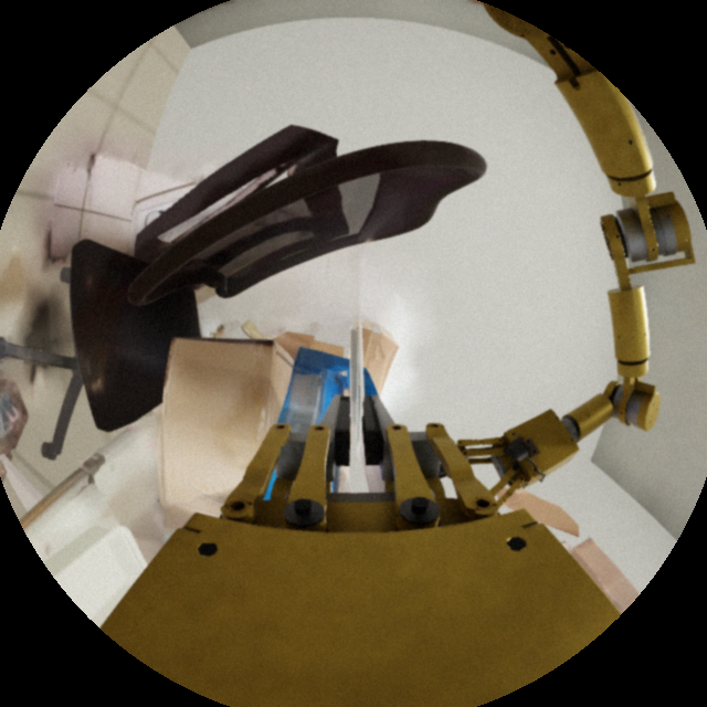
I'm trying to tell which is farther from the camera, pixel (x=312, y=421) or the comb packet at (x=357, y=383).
pixel (x=312, y=421)
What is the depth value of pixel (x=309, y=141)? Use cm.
26
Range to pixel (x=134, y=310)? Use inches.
18
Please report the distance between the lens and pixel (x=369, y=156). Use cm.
23
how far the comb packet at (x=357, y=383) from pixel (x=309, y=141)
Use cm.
32
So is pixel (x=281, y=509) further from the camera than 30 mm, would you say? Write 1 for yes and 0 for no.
1
